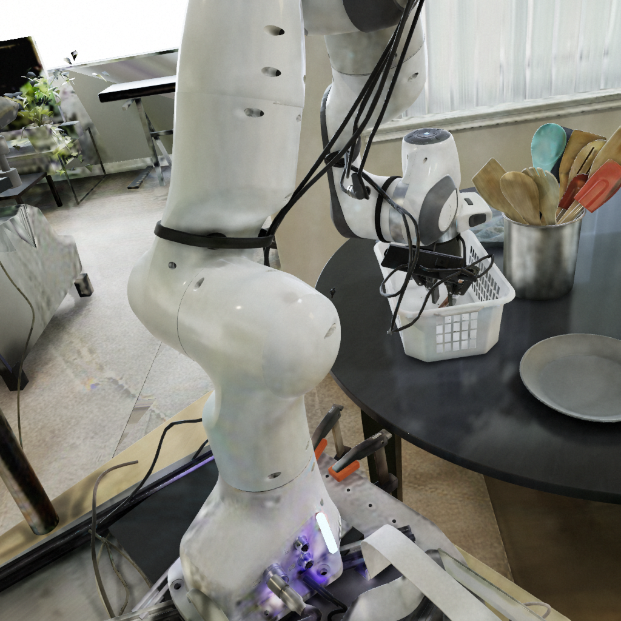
Q1. Is the distance from the camera to the spot at pixel x=492, y=490 greater than the distance to the wooden spoon at pixel x=520, y=198? (yes/no)
A1. Yes

Q2. Is the distance from the camera to the spot at pixel x=81, y=461 greater than the distance to the red utensil at pixel x=595, y=192? (yes/no)
A2. Yes

Q3. Is the distance from the camera to the spot at pixel x=439, y=540 greater than the distance to the dark gray plate at pixel x=592, y=362? (yes/no)
A3. No

Q4. Estimate the camera's range to the spot at pixel x=535, y=501. Use millimetres.
A4. 1574 millimeters

Q5. Tell me: the wooden fork at pixel x=547, y=210 or the spot at pixel x=79, y=401, which is nearer the camera?
A5. The wooden fork at pixel x=547, y=210

Q6. Give an estimate of the distance between the wooden fork at pixel x=547, y=210 and the spot at pixel x=79, y=401. Use millimetres.
A6. 1937 millimeters

